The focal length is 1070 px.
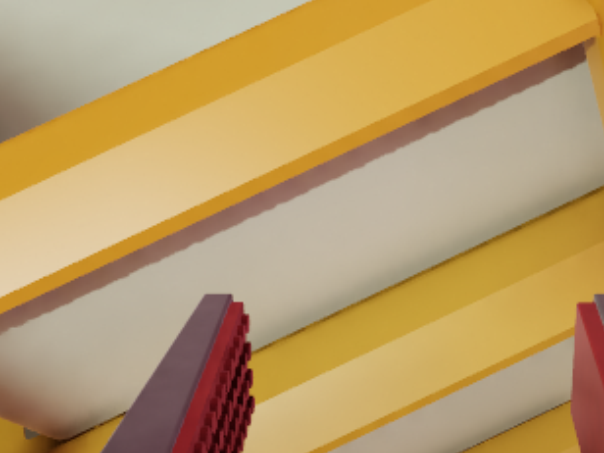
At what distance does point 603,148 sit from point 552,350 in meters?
0.12

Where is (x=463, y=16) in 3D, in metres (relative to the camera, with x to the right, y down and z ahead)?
(0.047, -0.061, 0.309)

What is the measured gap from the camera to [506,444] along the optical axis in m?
0.53

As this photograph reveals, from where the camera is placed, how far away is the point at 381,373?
1.376ft

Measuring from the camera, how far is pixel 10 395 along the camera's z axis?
0.42m

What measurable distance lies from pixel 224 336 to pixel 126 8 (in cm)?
40.3

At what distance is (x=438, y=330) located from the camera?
1.369 feet

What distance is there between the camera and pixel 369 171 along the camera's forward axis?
385 mm

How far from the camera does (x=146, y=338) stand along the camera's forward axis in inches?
16.58

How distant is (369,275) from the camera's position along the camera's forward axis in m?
0.43

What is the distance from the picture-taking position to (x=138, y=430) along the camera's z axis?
0.466 feet

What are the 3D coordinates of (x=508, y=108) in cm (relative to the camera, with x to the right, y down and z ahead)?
(7.5, -4.2, 38.0)

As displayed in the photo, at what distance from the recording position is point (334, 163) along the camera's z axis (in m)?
0.38

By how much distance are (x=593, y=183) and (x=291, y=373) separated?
14.6 cm

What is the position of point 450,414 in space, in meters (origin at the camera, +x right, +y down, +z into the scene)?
(0.071, 0.091, 0.511)
